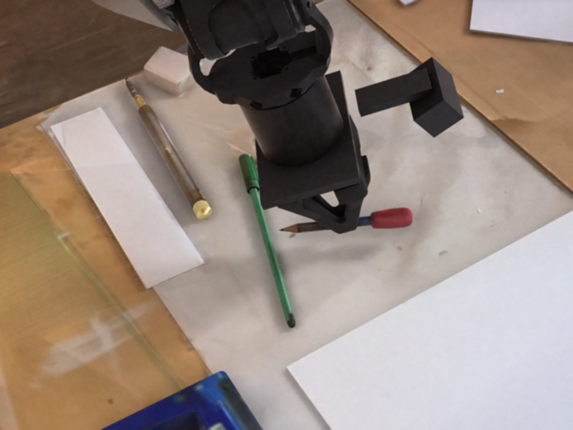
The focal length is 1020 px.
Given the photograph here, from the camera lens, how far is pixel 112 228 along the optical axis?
2.516 ft

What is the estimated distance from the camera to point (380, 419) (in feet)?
2.14

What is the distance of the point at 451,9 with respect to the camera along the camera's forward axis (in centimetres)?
93.9

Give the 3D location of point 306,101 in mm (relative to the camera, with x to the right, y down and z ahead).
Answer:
(12, -69, 619)

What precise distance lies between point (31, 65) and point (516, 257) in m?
1.76

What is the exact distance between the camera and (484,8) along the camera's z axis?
36.67 inches

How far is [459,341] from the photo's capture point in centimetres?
69.3

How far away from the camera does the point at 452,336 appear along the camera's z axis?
695 millimetres

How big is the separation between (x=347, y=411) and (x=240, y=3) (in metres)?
0.27

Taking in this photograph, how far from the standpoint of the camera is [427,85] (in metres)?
0.64

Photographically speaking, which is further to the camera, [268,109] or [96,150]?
[96,150]

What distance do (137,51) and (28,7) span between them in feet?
1.07

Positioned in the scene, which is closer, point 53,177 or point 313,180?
point 313,180

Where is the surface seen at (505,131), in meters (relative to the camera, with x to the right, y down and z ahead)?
(0.178, -0.068, 0.829)

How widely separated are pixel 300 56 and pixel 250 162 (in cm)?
18.9

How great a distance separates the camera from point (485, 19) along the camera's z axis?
3.020 ft
